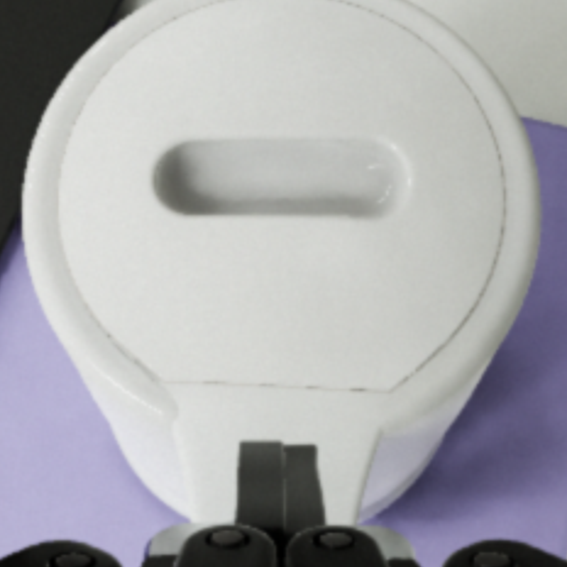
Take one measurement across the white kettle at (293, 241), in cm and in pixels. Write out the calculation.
True span ≈ 12.5 cm
Opposite edges: (107, 32), (452, 419)
Apparent span = sqrt((452 - 107)^2 + (419 - 32)^2) = 518 px
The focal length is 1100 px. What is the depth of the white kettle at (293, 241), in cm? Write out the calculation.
Depth = focal length * true span / apparent span = 1100 * 12.5 / 518 = 26.5 cm
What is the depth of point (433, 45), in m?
0.268
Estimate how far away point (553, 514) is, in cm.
40.9
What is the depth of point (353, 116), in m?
0.256
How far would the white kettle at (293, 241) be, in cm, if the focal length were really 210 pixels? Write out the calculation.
Depth = focal length * true span / apparent span = 210 * 12.5 / 518 = 5.1 cm
